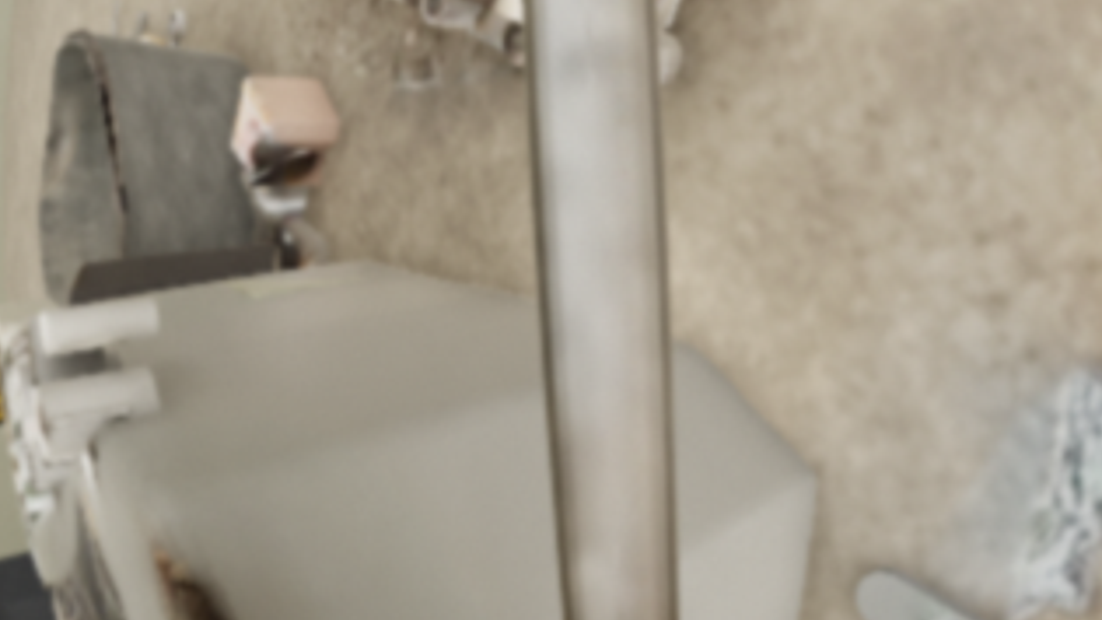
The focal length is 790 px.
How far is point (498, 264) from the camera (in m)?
0.415
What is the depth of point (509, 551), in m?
0.211
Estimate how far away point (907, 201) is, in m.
0.263
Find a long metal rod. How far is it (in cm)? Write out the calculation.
Position in the image: (606, 75)
Opposite edges: (538, 293), (671, 285)
Size in pixels = √((671 - 538)² + (293 - 285)²) = 133 px
Real size ≈ 1.1 cm
Depth = focal length × real size / size in pixels = 790 × 1.1 / 133 = 6.5 cm
